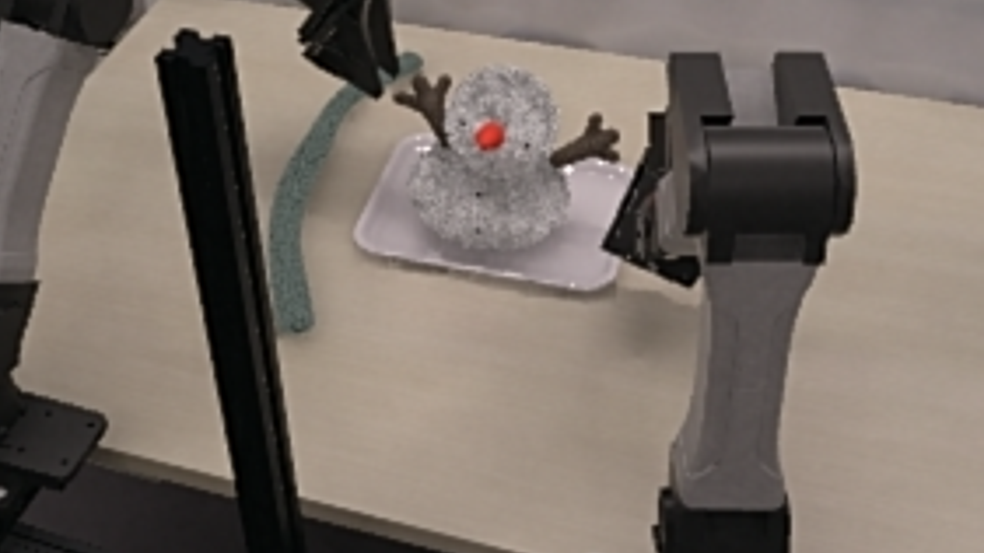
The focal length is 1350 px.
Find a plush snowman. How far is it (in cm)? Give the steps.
Position in the image: (495, 131)
Edge pixels: (409, 168), (612, 144)
Size in pixels = sqrt((612 - 409)^2 + (168 - 144)^2) = 204 px
Physical size: about 20.3 cm
Depth = focal length * physical size / size in pixels = 1350 * 20.3 / 204 = 134.3 cm
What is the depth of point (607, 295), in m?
1.282
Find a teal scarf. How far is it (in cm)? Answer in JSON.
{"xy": [288, 299], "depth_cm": 126.9}
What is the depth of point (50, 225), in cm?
139.3
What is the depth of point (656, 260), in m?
1.006
